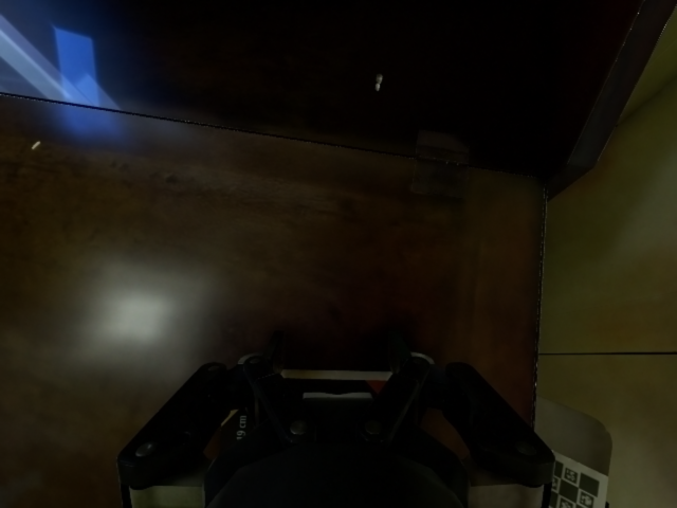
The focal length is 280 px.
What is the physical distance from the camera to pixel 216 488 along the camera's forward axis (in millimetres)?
83

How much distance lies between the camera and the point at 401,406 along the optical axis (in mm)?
107

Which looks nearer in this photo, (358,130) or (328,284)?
(328,284)

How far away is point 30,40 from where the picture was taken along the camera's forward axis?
11.16 inches

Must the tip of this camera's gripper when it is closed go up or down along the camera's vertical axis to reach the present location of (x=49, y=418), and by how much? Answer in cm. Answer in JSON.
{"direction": "down", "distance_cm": 5.7}

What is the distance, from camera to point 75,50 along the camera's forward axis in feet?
0.913

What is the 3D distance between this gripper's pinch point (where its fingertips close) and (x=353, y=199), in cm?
10.8

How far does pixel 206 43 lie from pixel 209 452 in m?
0.355

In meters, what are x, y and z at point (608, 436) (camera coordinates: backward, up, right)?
(-0.459, -0.296, 0.438)

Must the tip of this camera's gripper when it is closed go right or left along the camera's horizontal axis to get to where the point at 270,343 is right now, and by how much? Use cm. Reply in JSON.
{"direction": "left", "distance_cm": 4.0}

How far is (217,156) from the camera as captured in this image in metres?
0.239

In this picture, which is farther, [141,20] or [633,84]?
[141,20]

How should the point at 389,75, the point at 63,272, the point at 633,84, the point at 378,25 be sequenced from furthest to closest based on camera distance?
the point at 378,25 > the point at 389,75 > the point at 63,272 > the point at 633,84

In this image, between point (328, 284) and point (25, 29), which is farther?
point (25, 29)

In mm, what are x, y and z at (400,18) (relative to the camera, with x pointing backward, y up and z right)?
(-288, 240, 63)

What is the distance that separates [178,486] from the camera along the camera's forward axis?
0.293 feet

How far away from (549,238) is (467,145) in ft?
2.929

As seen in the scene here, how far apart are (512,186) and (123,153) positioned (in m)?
0.324

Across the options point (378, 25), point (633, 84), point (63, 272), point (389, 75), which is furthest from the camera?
point (378, 25)

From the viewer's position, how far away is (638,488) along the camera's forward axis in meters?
0.523

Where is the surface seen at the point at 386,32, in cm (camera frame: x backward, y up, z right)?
(-28.2, 22.0, 4.8)

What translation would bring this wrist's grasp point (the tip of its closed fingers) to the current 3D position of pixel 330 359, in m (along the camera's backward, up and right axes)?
(-0.003, -0.015, -0.004)

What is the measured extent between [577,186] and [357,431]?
1.052 metres

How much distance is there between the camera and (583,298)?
732mm

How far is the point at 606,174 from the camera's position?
738mm

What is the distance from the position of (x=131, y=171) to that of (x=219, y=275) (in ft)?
0.397

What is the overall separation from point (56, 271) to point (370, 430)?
0.885ft
